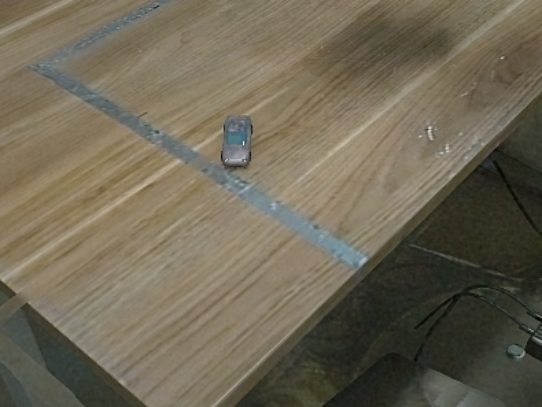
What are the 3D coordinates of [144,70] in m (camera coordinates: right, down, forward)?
(-0.146, -0.154, 0.835)

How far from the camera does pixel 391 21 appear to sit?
35.90 inches

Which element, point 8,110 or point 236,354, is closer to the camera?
point 236,354

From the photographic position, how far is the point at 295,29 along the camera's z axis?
89.9 centimetres

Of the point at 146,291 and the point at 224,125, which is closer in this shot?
the point at 146,291

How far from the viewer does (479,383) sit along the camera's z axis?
1523mm

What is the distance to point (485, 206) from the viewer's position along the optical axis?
6.300ft

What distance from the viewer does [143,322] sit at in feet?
1.876

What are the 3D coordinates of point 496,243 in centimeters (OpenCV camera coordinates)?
(57.2, 10.2, 182.2)

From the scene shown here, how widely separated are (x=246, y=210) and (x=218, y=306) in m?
0.115

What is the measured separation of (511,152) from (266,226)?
1535 millimetres

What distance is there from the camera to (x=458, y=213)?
1902mm

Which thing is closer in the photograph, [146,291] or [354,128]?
[146,291]

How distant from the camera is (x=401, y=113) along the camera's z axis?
0.773m

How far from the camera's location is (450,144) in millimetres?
734

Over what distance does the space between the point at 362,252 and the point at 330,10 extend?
42.3 centimetres

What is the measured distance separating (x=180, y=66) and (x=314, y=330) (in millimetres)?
927

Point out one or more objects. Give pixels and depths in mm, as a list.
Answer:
- small mauve toy car (236, 126): 724 mm
